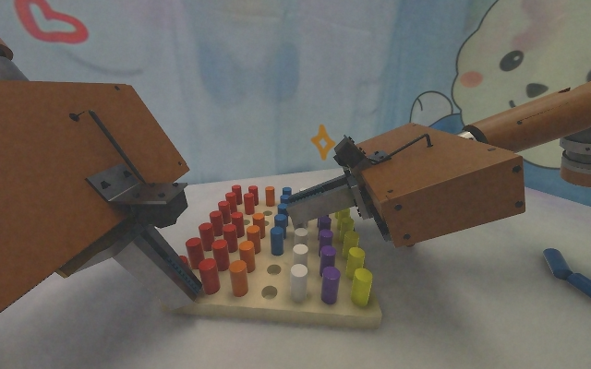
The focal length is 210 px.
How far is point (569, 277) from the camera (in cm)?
21.9
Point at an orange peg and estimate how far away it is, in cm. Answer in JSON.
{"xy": [248, 250], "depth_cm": 19.8}
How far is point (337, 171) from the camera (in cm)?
52.8
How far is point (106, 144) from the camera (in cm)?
14.2
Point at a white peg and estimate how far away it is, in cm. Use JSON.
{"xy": [299, 281], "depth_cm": 17.2}
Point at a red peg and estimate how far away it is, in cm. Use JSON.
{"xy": [208, 265], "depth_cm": 18.0}
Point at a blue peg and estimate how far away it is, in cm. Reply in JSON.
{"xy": [276, 250], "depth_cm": 22.8}
